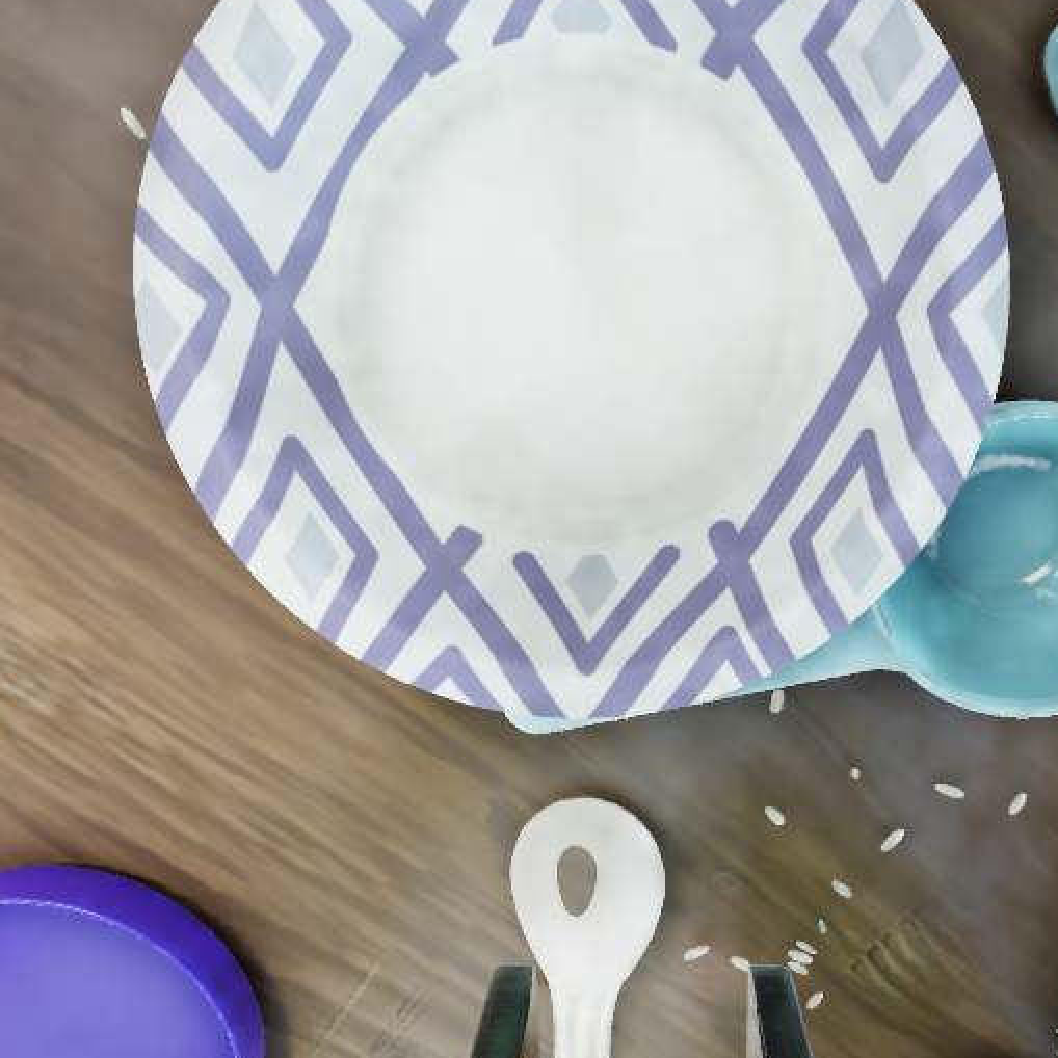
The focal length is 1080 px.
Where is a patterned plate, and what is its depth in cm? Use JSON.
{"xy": [716, 354], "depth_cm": 22.3}
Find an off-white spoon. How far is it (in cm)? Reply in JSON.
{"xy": [568, 948], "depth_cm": 26.4}
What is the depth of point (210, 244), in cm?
18.6
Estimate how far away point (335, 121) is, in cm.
19.6
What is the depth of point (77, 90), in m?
0.208
